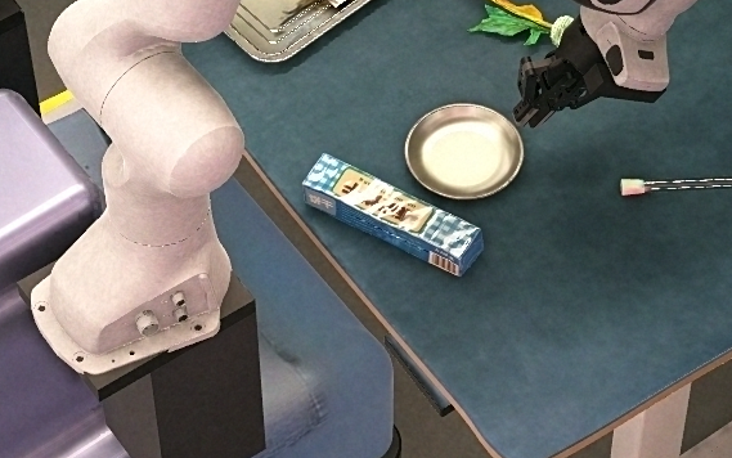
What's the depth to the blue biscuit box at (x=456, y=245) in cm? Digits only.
318
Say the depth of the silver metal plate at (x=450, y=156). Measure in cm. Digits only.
330
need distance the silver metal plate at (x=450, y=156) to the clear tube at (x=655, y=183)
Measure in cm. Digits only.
24
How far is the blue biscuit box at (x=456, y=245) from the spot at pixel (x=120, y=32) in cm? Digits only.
52
